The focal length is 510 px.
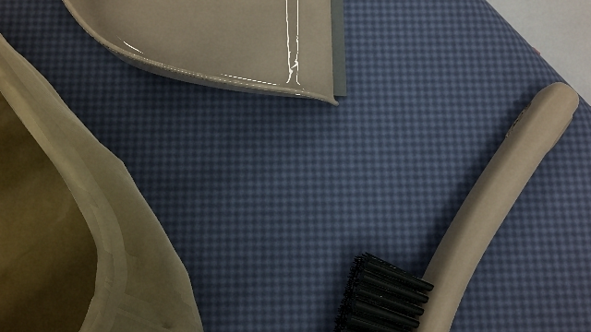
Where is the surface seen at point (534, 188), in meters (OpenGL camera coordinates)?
(0.149, -0.014, -0.320)

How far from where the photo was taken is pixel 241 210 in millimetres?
312

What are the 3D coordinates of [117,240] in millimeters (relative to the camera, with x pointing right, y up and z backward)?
(-59, -25, -171)

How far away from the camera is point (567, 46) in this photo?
0.39 m

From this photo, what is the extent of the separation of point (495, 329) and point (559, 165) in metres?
0.11

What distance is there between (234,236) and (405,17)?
7.21 inches

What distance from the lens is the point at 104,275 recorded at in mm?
163

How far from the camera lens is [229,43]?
13.13 inches

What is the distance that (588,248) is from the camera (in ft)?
1.03

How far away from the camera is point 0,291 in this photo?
0.962 ft

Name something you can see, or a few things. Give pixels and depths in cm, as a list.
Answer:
- beige brush [431,307]: 27.0 cm

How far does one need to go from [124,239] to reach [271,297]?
0.14m

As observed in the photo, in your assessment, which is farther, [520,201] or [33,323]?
[520,201]

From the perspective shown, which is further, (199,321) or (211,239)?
(211,239)

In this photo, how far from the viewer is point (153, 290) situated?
0.640 ft

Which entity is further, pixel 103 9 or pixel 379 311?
pixel 103 9

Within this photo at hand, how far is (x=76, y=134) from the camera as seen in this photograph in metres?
0.19

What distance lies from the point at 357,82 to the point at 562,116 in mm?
123
